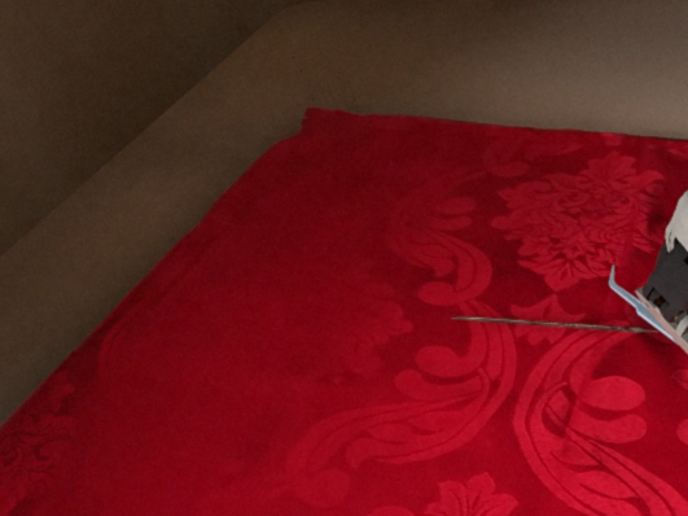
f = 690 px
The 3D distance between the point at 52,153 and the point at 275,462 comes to 0.807 metres.
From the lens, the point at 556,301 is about 0.516 metres away.
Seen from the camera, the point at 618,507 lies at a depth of 0.368 metres.
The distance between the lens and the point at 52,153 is 1.097 metres.
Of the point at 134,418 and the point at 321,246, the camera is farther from the point at 321,246.
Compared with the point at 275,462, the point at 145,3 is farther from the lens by 0.831 metres.
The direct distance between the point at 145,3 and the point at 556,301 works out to 1.038 metres.
